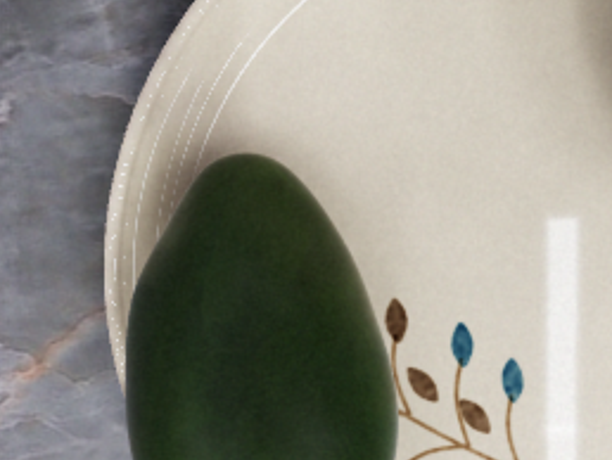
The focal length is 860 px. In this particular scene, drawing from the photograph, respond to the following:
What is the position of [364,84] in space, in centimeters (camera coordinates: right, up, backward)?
(1.4, 3.5, -21.5)

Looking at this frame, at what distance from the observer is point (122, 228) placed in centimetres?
20.7

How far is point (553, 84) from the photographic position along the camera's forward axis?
0.706 feet

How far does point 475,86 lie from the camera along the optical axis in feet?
0.705

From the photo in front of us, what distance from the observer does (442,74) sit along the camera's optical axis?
0.215 m

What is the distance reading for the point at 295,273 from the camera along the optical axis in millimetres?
173

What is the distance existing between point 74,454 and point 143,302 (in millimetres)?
71

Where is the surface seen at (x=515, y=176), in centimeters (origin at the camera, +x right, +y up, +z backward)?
(5.2, 1.3, -21.6)

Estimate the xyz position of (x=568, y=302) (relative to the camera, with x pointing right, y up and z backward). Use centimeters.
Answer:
(6.6, -1.9, -21.9)

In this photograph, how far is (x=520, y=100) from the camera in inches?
8.48

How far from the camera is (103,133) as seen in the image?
0.221 metres

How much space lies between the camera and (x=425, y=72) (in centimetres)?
21.5

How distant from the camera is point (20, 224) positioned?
0.223 meters
